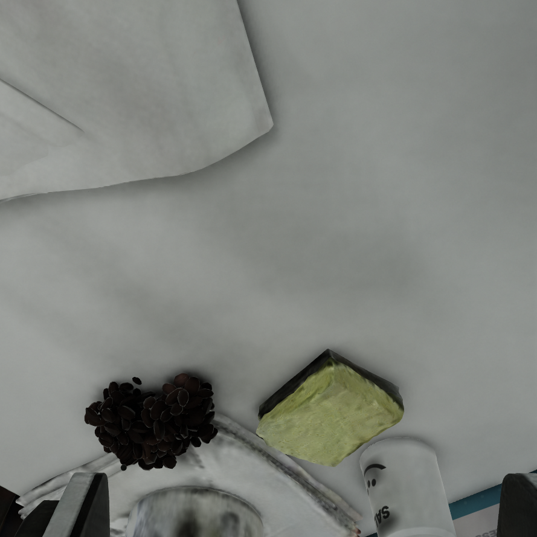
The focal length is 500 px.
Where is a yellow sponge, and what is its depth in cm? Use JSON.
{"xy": [328, 406], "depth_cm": 24.4}
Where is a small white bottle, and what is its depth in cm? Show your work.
Location: (398, 522)
Opposite edges: (372, 512), (445, 494)
Apparent span = √((445 − 372)² + (512 − 494)²) = 75 px
Actual span ≈ 4.1 cm
Depth = focal length × actual span ÷ apparent span = 500 × 4.1 ÷ 75 = 27.3 cm
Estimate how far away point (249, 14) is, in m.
0.17
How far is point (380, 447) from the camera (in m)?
0.29
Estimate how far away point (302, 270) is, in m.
0.23
